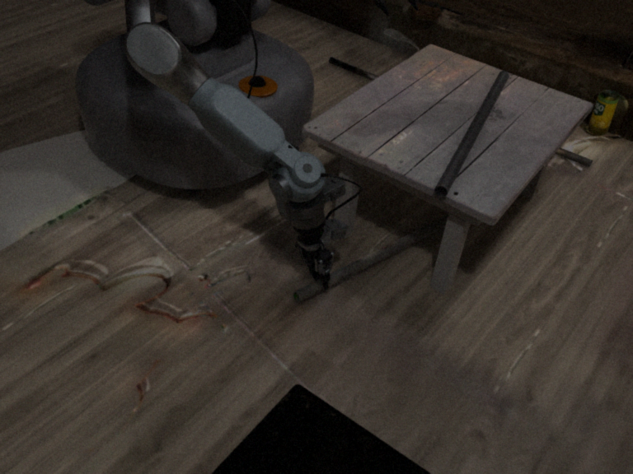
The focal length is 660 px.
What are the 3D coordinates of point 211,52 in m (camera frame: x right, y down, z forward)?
(-0.249, -0.439, 1.563)

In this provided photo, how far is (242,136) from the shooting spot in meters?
1.199

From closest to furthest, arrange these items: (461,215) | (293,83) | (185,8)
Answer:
(461,215) → (185,8) → (293,83)

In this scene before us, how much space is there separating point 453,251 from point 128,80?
2.858 feet

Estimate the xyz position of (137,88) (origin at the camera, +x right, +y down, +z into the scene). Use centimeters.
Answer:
(-42.6, -35.3, 156.4)

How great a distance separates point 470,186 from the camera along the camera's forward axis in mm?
1332

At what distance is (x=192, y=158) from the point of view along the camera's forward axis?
153.9cm

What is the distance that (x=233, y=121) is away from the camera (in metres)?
1.194

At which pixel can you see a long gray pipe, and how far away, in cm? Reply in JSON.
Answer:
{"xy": [495, 88], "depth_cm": 159.3}

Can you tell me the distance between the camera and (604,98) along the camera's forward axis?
1.976m

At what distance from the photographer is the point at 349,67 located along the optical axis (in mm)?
2244

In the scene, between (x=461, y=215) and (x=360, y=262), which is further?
(x=360, y=262)

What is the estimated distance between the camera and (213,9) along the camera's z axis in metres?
1.471

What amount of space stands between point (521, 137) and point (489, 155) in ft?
0.395

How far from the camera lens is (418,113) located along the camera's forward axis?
1531 mm

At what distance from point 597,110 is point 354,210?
938mm

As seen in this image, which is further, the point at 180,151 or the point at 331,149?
the point at 180,151

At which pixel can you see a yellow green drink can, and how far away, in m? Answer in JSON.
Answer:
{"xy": [603, 118], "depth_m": 2.013}

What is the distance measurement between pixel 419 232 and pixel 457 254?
0.624ft
